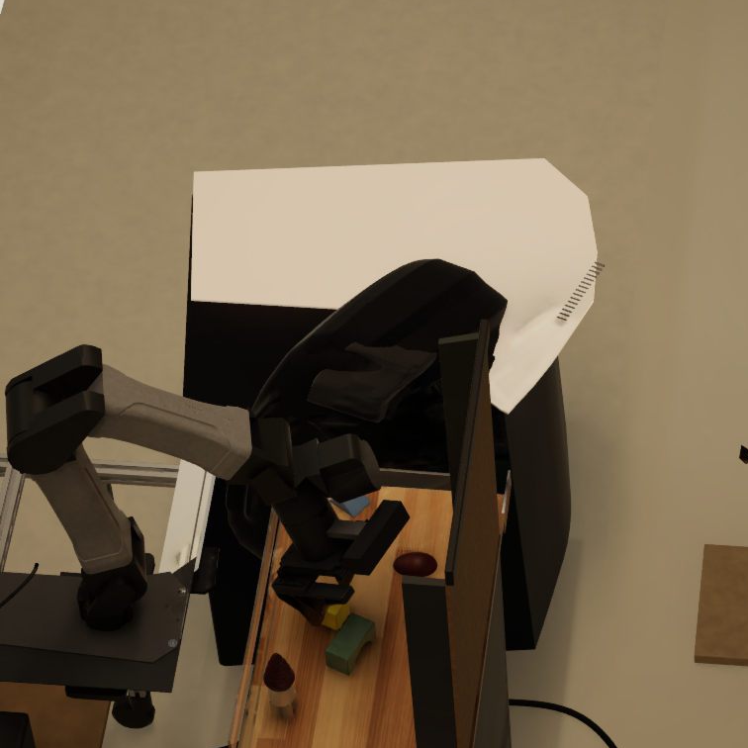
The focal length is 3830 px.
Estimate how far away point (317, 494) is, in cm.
414.9
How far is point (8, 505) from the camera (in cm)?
441.3
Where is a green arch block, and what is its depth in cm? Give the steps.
Pixel: (355, 632)
Opposite edges: (333, 668), (367, 619)
Apparent size = √((367 − 333)² + (668 − 619)²) = 60 px
Actual size ≈ 6.7 cm
Distance = focal length × actual size / apparent size = 3830 × 6.7 / 60 = 427.7 cm
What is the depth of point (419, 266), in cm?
458.1
